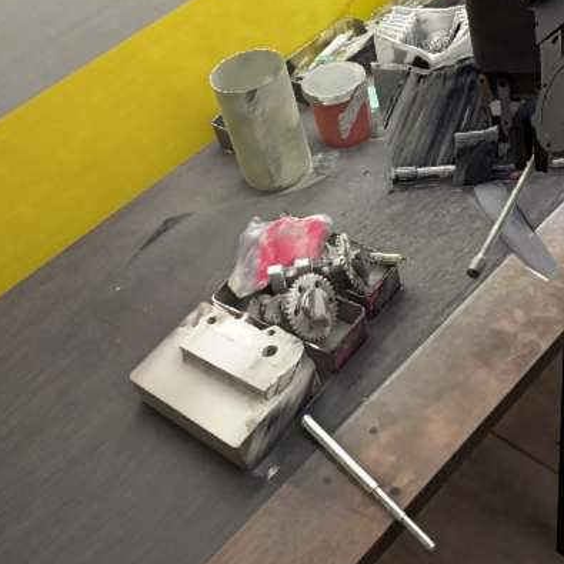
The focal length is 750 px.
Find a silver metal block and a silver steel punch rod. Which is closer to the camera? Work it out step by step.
Silver metal block: at (216, 403), depth ≈ 72.4 cm
Silver steel punch rod: at (430, 546), depth ≈ 61.3 cm
Depths: 61.3 < 72.4
Closer: silver steel punch rod
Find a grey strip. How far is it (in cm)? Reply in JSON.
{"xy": [537, 257], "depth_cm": 81.0}
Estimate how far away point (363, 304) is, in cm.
78.7
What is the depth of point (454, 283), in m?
0.817
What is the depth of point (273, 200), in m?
0.988
